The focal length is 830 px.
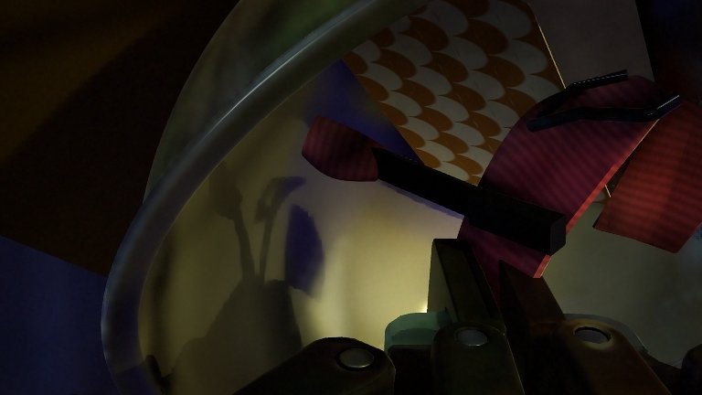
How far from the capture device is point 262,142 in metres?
0.214

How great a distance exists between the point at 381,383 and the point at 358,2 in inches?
2.01

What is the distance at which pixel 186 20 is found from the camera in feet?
0.625

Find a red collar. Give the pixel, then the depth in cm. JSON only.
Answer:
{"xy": [583, 146], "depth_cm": 14.6}

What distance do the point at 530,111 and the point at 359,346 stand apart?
0.202ft

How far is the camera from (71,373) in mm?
731

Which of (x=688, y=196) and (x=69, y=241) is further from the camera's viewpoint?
(x=69, y=241)

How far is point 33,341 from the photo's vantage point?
0.778 m

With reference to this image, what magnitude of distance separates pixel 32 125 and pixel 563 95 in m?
0.129

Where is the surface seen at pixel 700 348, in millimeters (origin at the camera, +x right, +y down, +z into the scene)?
(52, 22, 123)

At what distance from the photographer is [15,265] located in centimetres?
84.0

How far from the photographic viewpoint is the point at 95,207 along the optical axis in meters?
0.233

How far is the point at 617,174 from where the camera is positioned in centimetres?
25.2

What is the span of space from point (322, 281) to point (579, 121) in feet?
0.371

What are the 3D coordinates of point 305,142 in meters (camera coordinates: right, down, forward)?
(-0.009, -0.011, 0.169)

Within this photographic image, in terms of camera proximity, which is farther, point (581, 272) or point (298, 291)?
point (581, 272)

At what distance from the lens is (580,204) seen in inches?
5.66

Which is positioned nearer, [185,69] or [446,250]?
[446,250]
